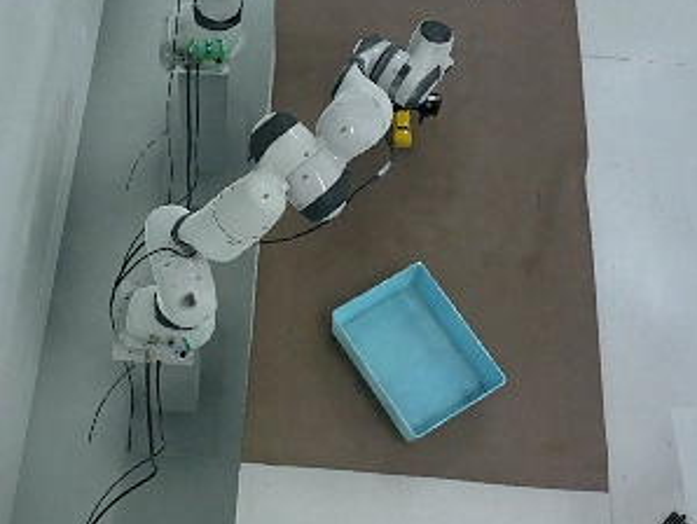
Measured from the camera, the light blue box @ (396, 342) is 1.97 m away.
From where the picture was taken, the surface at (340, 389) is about 1.91 m away.
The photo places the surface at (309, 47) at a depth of 2.26 m.
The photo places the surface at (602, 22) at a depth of 2.41 m.
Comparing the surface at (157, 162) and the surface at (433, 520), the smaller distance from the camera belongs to the surface at (433, 520).
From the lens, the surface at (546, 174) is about 2.20 m away.
